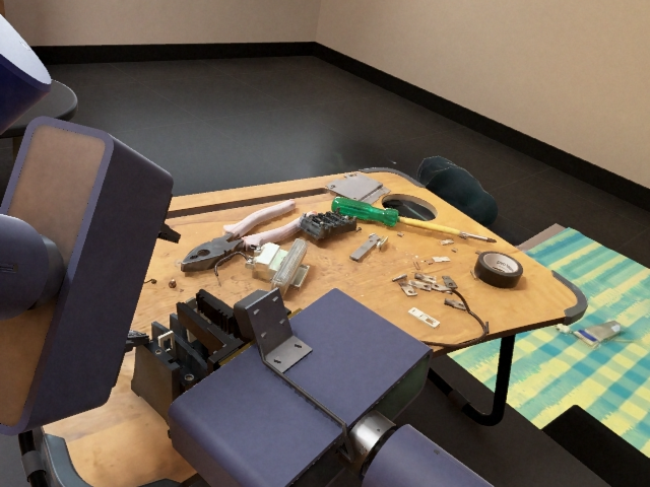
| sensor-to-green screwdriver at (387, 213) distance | 766 mm |
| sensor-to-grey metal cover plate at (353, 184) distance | 859 mm |
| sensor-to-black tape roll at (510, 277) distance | 684 mm |
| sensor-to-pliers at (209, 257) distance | 621 mm |
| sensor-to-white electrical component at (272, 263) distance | 620 mm |
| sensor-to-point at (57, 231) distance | 282 mm |
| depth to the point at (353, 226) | 748 mm |
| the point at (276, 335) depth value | 367 mm |
